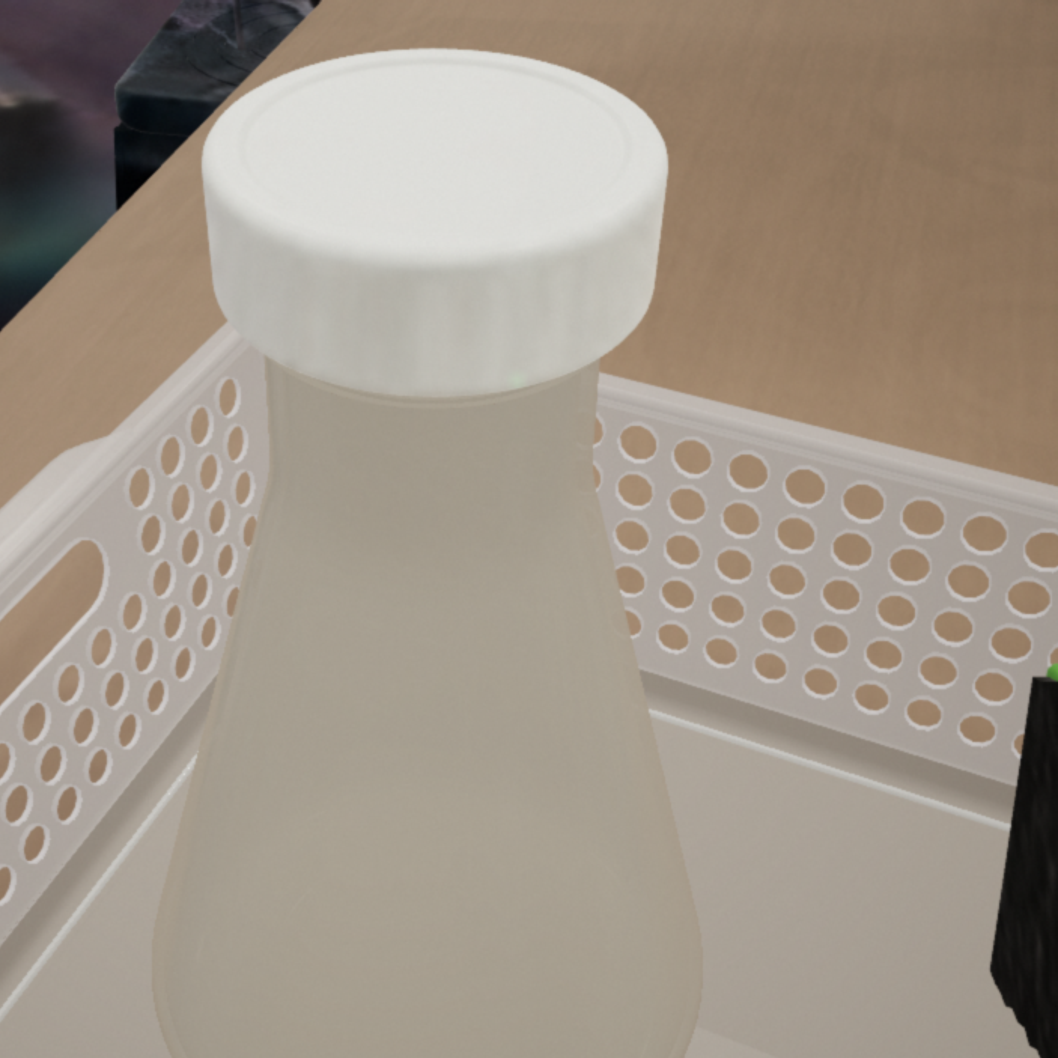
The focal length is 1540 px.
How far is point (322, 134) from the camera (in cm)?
18.2
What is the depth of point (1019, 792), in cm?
9.8
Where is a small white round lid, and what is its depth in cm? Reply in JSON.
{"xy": [449, 208], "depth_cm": 16.8}
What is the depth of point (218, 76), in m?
1.206
